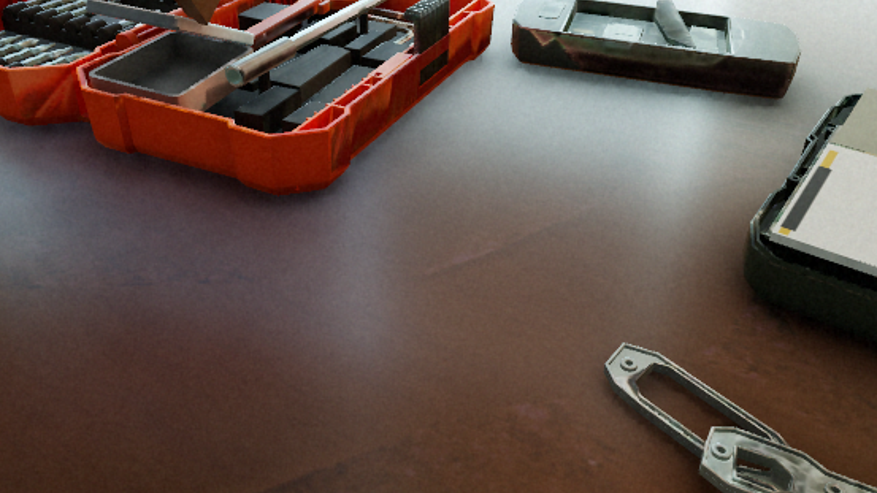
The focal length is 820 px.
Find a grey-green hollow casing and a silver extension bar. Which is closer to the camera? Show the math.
Grey-green hollow casing: at (568, 42), depth ≈ 30.6 cm
Silver extension bar: at (249, 67), depth ≈ 24.2 cm
Depths: 24.2 < 30.6
Answer: silver extension bar
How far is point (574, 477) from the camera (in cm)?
15.3
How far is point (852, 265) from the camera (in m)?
0.182
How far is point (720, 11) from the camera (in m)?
0.386
